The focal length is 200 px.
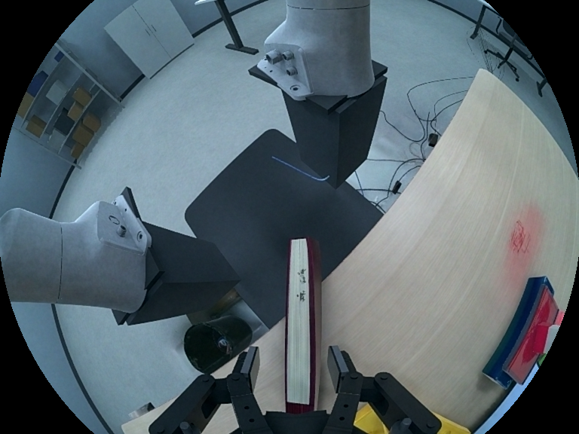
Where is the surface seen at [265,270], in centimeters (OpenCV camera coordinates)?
(-9.0, 20.5, 74.4)

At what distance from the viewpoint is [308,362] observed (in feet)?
0.54

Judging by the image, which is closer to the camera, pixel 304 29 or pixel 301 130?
pixel 304 29

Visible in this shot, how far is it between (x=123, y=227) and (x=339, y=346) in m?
0.34

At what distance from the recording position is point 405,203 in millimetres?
211

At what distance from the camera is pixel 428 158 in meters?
0.22

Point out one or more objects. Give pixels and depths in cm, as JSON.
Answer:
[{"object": "dark red folding fan", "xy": [305, 370], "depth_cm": 16.3}]

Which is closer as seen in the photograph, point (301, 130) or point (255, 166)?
point (301, 130)

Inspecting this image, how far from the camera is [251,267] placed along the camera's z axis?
2.485 ft

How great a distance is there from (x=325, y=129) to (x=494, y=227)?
32.1 cm

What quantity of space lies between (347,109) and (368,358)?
0.34 m

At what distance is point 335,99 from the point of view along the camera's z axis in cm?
25.5

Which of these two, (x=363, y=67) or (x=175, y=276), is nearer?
(x=363, y=67)

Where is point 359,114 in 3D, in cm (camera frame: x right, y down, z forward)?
(12.1, -17.9, 30.5)

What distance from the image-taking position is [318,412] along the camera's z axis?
6.7 centimetres

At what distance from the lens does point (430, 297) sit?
0.18 meters

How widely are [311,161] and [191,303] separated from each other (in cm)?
46.1

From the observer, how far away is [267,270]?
0.74 meters
